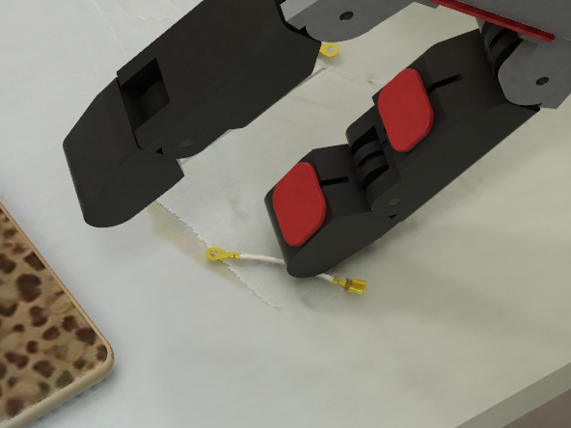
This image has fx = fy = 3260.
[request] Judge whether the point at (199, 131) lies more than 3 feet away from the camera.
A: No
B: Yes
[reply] B
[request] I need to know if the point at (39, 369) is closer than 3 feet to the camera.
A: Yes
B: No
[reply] B
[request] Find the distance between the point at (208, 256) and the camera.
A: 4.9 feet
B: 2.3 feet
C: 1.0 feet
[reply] A
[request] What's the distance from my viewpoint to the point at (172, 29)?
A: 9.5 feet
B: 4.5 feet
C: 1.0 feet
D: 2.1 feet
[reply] B
